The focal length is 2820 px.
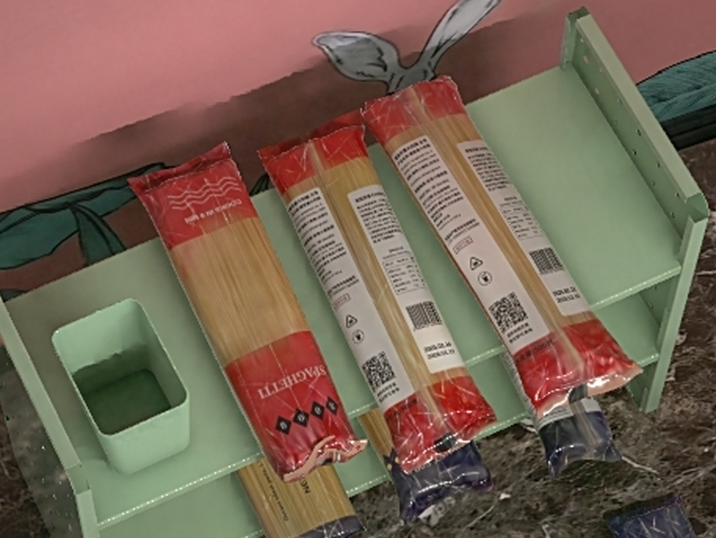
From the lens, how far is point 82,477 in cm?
204.1

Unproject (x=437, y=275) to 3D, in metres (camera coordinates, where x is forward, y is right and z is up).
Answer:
(2.115, 0.060, -0.005)

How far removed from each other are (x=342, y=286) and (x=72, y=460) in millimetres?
256

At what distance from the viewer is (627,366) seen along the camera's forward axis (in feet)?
6.778

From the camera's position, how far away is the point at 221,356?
80.86 inches

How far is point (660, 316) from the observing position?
224.8 centimetres

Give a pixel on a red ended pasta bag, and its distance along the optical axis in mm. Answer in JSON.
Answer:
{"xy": [184, 204], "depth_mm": 2105}

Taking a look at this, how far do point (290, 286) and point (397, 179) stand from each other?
0.448 ft

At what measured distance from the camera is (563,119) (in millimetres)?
2176

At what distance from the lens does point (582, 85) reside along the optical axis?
219.0 cm

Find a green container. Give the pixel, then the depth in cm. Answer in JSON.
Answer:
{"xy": [96, 348], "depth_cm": 203.0}

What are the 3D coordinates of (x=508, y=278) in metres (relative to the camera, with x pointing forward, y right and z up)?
(2.071, 0.110, -0.007)

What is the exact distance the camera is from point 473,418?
2.038m

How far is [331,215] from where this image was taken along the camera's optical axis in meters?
2.107
